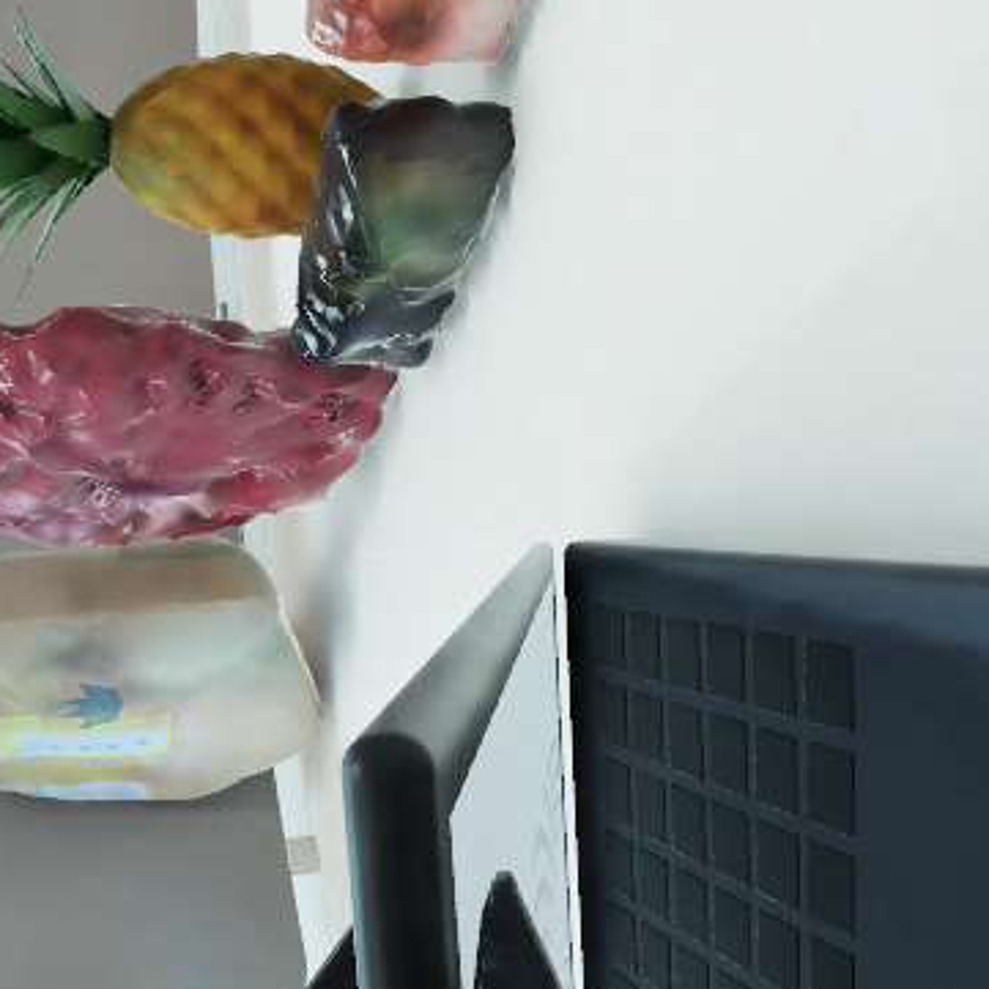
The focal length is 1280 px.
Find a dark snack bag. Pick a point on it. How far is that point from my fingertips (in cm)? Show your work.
Where the fingertips would meet: pixel (461, 908), depth ≈ 10.6 cm
Dark snack bag: pixel (445, 168), depth ≈ 38.9 cm
Ahead = object depth − fingertip depth = 38.9 − 10.6 = 28.3 cm
Right of the fingertips ≈ -3.7 cm
Down from the fingertips ≈ -13.4 cm
Total distance = √(ahead² + right² + down²) = √(28.3² + (-3.7)² + (-13.4)²) = 31.5 cm
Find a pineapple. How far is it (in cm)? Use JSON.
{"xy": [245, 130], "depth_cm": 45.0}
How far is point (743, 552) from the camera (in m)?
0.250
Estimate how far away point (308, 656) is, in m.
0.733
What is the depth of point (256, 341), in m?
0.501
